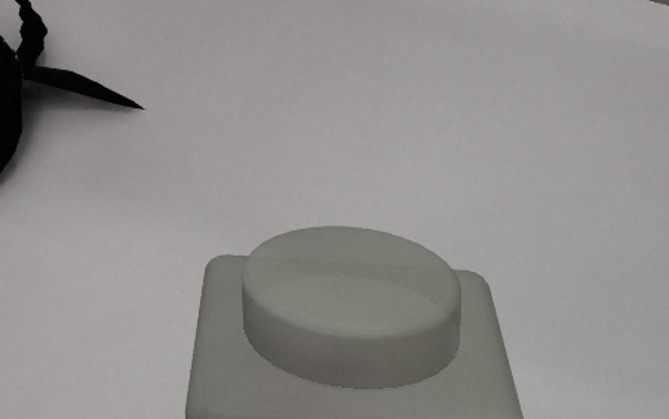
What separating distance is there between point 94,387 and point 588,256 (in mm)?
77

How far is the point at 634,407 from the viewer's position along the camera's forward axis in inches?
7.12

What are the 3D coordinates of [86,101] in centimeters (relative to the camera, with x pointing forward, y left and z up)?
(23.1, 4.6, 2.0)

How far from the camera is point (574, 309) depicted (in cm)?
18.9

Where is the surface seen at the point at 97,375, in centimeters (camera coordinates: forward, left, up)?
(18.9, 3.6, -2.5)

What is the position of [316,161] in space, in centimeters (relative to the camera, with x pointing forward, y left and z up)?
(21.1, 0.3, 0.8)

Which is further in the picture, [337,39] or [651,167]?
[337,39]

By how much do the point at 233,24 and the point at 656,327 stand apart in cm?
9.2

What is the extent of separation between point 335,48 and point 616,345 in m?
0.07

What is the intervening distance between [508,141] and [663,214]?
0.03 metres

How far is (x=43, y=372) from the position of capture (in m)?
0.19

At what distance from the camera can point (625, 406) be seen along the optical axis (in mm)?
181

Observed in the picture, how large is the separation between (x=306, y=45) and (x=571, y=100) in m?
0.05

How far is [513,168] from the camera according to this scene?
19.8 cm

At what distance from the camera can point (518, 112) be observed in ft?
0.66

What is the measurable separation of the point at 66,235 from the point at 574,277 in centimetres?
8.8

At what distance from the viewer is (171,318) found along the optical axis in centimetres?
19.9

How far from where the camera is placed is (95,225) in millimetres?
219

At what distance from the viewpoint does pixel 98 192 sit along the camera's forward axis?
225 millimetres

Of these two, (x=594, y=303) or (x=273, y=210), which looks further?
(x=273, y=210)
